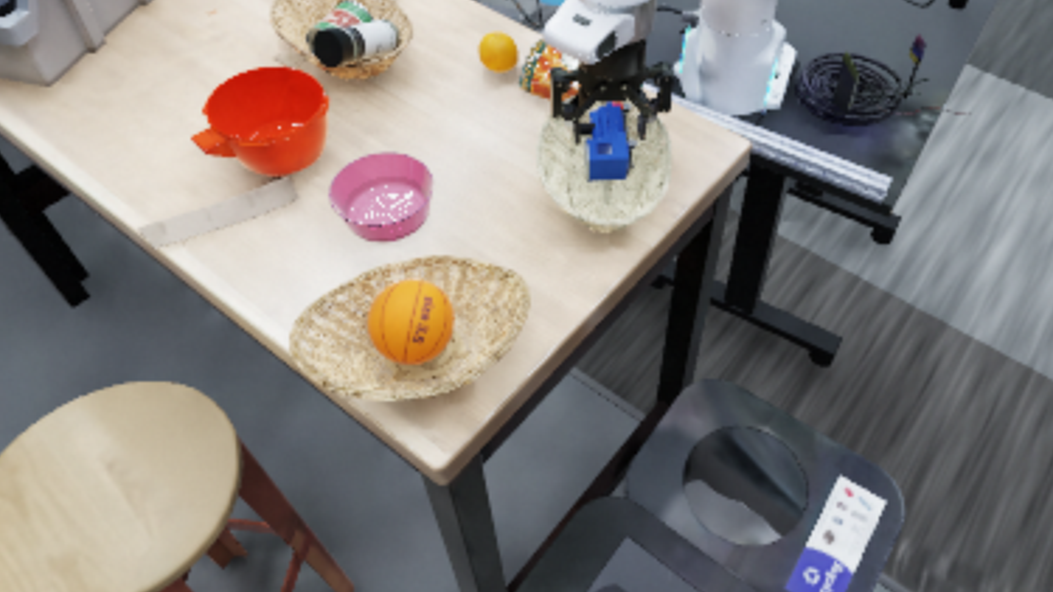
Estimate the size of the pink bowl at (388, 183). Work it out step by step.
Physical span: about 11.8 cm
Edge pixels: (329, 197), (431, 197)
Apparent span = 431 - 329 = 102 px
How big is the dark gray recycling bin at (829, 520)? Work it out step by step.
Physical span: about 39.7 cm
Edge pixels: (666, 412), (875, 581)
Apparent span = sqrt((875 - 666)^2 + (581 - 412)^2) = 269 px
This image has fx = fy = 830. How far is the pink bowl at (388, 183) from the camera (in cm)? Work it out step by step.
Depth = focal length * physical span / apparent span = 830 * 11.8 / 102 = 96.0 cm
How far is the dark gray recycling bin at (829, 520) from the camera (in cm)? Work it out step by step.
Depth = focal length * physical span / apparent span = 830 * 39.7 / 269 = 122.5 cm
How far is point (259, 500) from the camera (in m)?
1.25
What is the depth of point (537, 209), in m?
1.02
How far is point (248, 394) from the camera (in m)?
1.95
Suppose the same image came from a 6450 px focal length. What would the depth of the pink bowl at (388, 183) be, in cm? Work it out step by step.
Depth = focal length * physical span / apparent span = 6450 * 11.8 / 102 = 746.2 cm
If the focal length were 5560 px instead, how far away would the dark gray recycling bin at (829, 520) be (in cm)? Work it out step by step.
Depth = focal length * physical span / apparent span = 5560 * 39.7 / 269 = 820.6 cm
